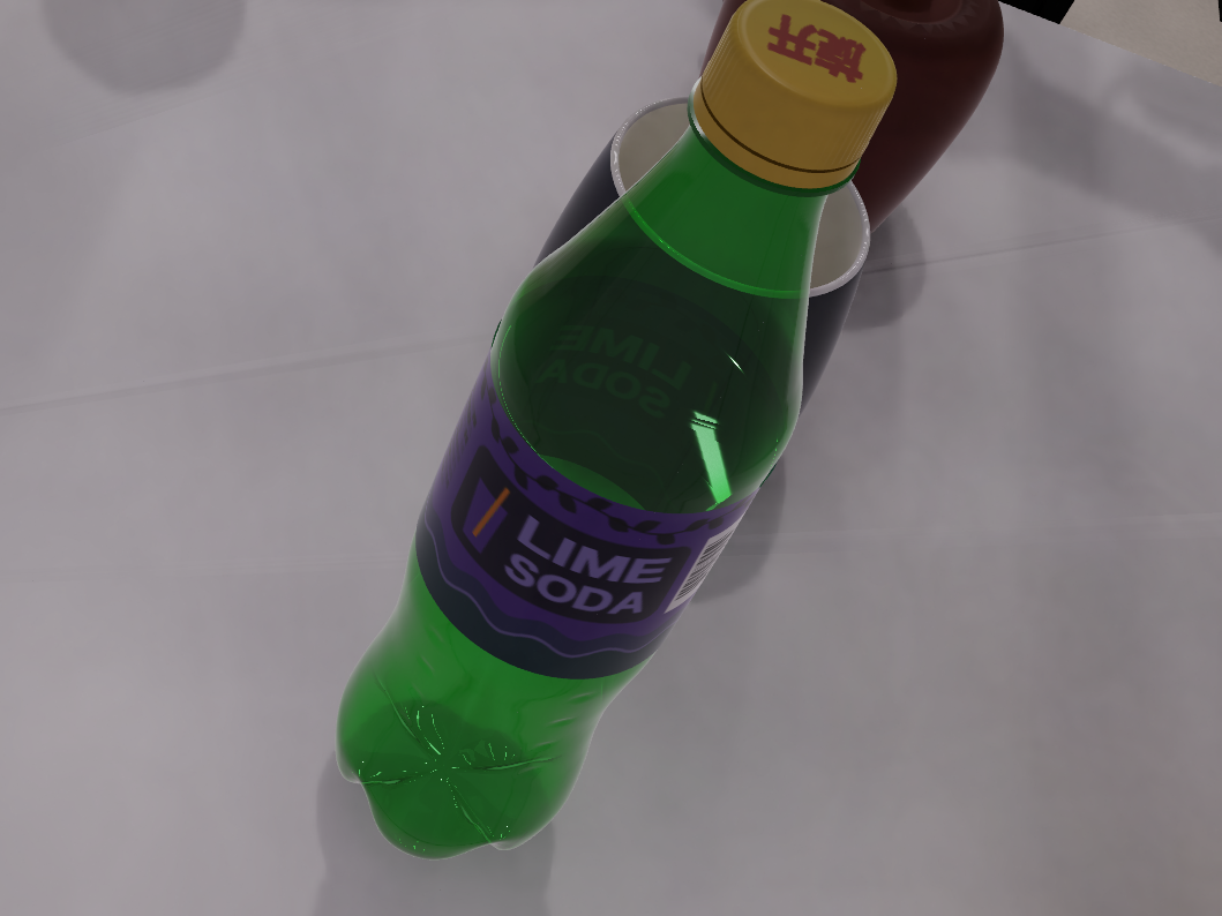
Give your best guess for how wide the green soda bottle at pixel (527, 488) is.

5.9 centimeters

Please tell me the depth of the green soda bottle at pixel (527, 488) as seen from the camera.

37.5 centimeters

